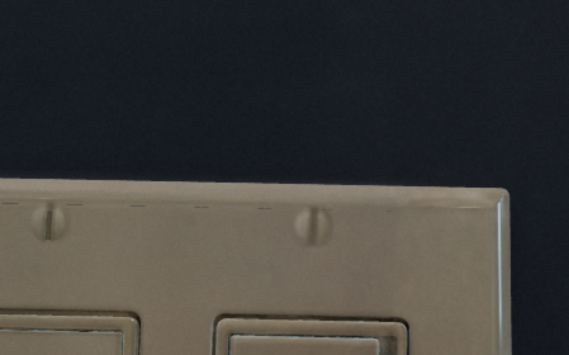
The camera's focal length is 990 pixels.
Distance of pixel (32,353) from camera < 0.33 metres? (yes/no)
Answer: Yes
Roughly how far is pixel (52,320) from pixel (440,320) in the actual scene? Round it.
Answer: Approx. 0.07 metres
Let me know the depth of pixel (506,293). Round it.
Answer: Approx. 0.17 metres
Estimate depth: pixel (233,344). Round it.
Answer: Approx. 0.17 metres
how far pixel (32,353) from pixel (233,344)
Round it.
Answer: Approx. 0.03 metres
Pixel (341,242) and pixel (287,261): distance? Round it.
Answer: Approx. 0.01 metres
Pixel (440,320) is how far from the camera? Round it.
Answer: Approx. 0.17 metres
